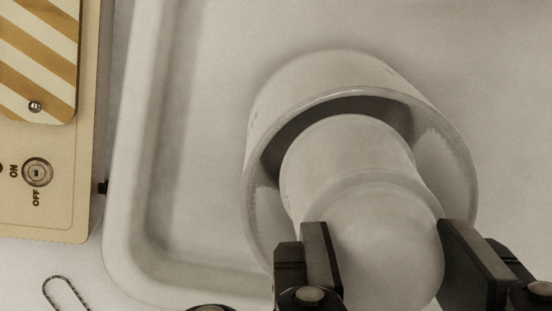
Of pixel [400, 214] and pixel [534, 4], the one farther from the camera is pixel [534, 4].
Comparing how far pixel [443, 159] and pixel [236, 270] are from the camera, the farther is pixel [236, 270].
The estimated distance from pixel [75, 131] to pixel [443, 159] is 6 in.
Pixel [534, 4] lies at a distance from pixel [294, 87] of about 5 in.
